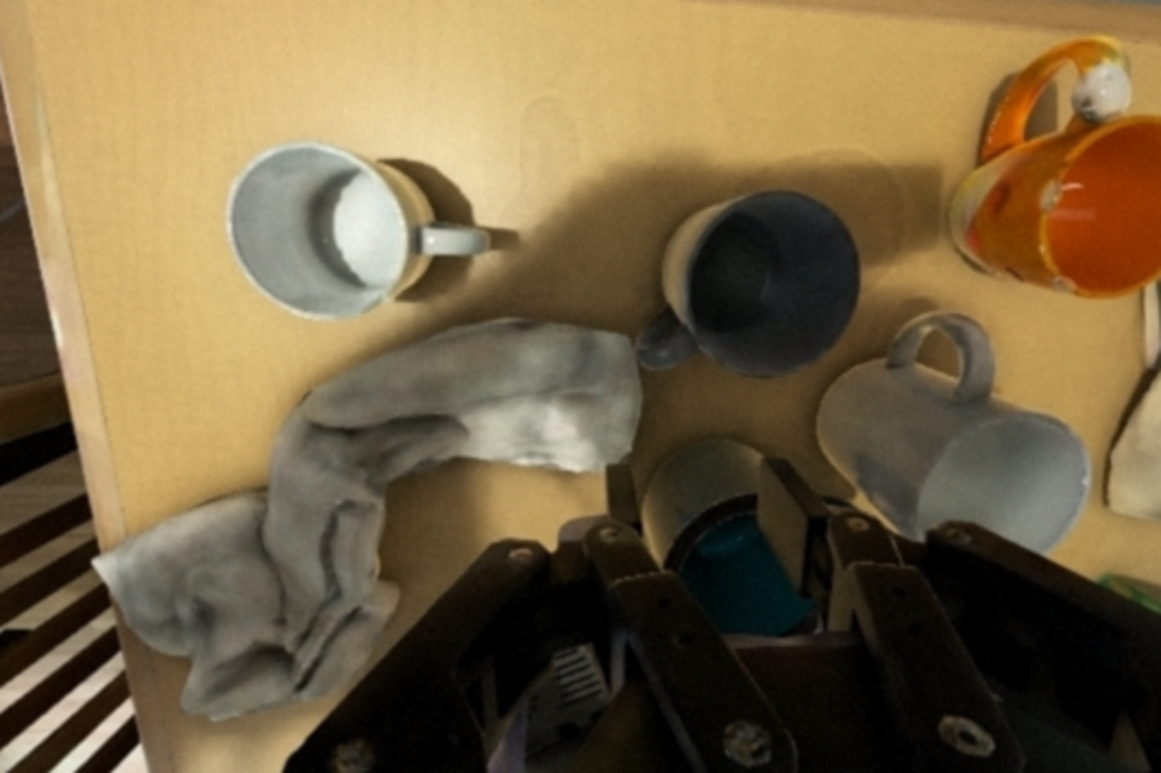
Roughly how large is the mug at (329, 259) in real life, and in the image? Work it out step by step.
True size ~ 8.3 cm
Endpoints: (292, 312), (394, 169)
Apparent size = sqrt((394 - 292)**2 + (312 - 169)**2) = 176 px
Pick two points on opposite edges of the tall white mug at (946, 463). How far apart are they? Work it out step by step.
True size ~ 8.3 cm
Endpoints: (885, 518), (1014, 403)
Apparent size = sqrt((1014 - 885)**2 + (518 - 403)**2) = 173 px
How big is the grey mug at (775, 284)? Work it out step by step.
True size ~ 10.6 cm
Endpoints: (662, 275), (860, 291)
Apparent size = sqrt((860 - 662)**2 + (291 - 275)**2) = 199 px
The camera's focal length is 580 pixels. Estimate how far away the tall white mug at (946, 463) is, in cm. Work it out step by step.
Distance from the camera = focal length * true size / apparent size = 580 * 8.3 / 173 = 27.8 cm
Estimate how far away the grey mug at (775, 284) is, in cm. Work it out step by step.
Distance from the camera = focal length * true size / apparent size = 580 * 10.6 / 199 = 30.9 cm
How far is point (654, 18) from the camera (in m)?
0.320
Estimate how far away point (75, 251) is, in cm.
32.5
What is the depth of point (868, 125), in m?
0.346
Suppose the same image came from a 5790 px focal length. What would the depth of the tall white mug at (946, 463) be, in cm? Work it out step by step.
Distance from the camera = focal length * true size / apparent size = 5790 * 8.3 / 173 = 277.8 cm
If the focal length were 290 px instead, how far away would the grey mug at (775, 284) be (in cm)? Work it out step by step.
Distance from the camera = focal length * true size / apparent size = 290 * 10.6 / 199 = 15.4 cm
